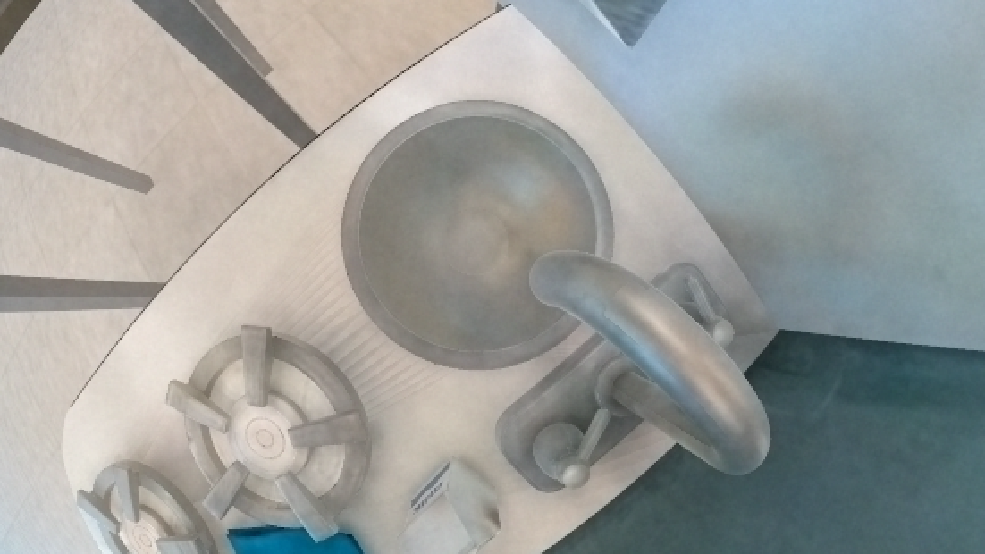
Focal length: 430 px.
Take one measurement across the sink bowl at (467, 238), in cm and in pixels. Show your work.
Physical span ≈ 16.2 cm
Edge pixels: (418, 357), (531, 111)
Span in the image = √((531 - 418)² + (357 - 111)²) = 271 px
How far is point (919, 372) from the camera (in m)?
0.138
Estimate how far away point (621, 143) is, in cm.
25.6
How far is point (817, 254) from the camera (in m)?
0.175
